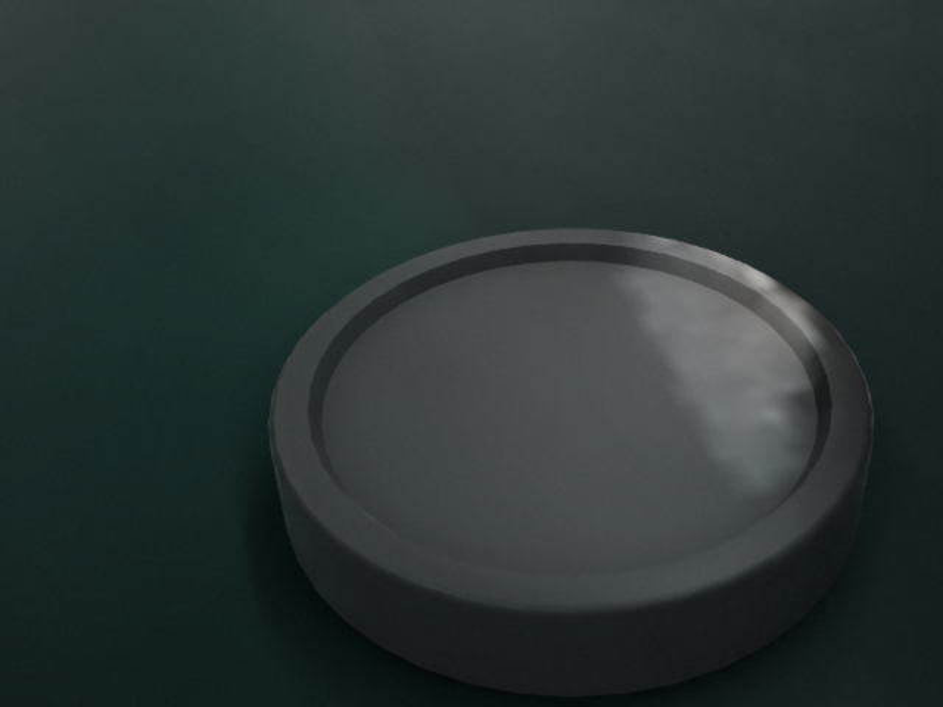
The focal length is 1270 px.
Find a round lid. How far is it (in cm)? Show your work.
Location: (679, 508)
Edges: (272, 462), (868, 462)
Size in pixels = 868 − 272 = 596 px
Actual size ≈ 9.6 cm
Distance from the camera = focal length × actual size / size in pixels = 1270 × 9.6 / 596 = 20.5 cm
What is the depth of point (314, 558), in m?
0.205
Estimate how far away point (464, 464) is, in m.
0.210
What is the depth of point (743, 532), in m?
0.194
